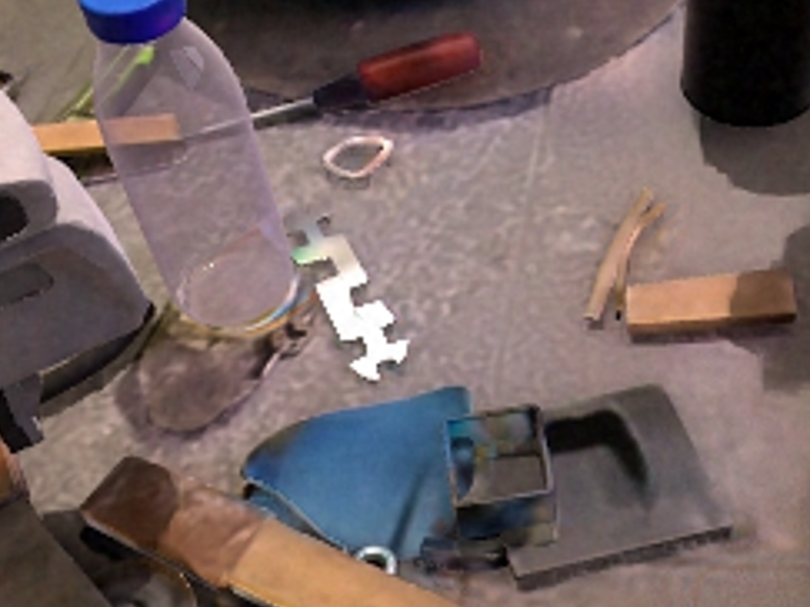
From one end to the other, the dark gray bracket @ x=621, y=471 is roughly 11.2cm.
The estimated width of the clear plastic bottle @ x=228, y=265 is 6.2cm.
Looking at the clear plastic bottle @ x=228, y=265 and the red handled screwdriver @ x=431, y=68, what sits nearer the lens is the clear plastic bottle.
